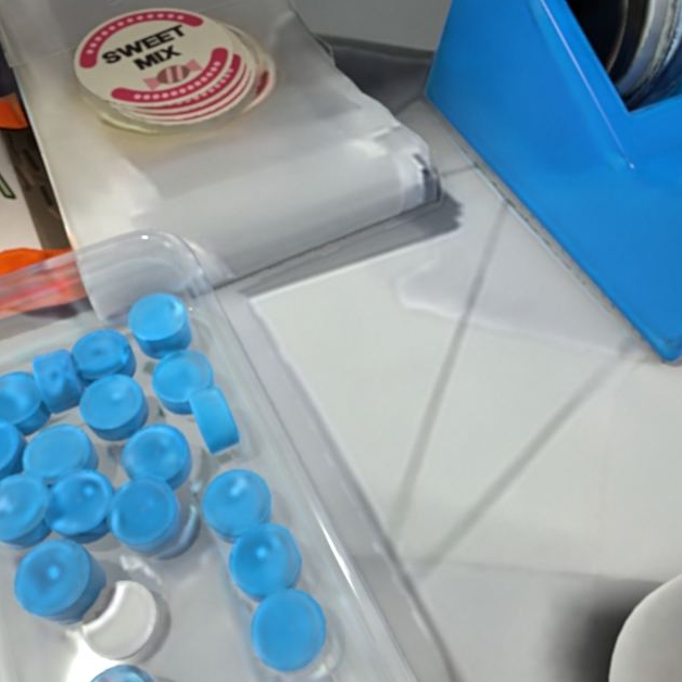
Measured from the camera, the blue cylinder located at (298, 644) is 157 mm away.
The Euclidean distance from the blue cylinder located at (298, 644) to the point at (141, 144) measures 183 mm.
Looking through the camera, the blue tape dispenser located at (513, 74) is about 236 mm away.
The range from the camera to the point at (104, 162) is 238 mm.
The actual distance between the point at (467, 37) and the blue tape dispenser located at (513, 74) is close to 30 mm.
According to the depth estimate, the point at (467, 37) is 252 mm from the camera.
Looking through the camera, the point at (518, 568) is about 178 mm away.
